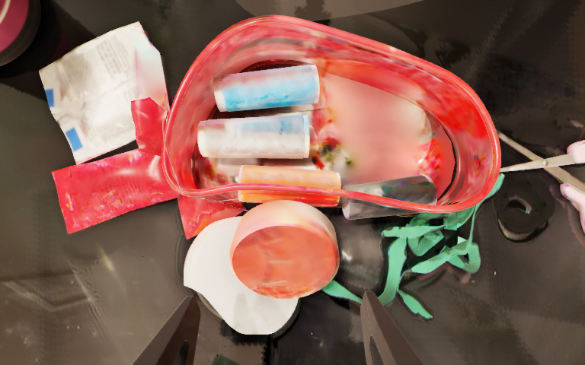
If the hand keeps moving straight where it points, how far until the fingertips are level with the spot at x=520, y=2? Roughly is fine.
0.15m
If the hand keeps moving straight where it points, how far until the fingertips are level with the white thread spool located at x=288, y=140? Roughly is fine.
0.06m
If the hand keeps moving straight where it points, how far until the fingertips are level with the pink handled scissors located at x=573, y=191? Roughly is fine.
0.06m
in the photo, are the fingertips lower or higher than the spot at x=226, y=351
higher
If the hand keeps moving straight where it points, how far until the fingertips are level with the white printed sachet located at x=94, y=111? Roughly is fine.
0.10m
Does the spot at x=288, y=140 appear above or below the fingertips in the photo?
above
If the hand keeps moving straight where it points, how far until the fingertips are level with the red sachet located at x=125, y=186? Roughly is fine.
0.07m
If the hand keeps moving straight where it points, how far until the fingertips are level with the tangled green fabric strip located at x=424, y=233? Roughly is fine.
0.05m
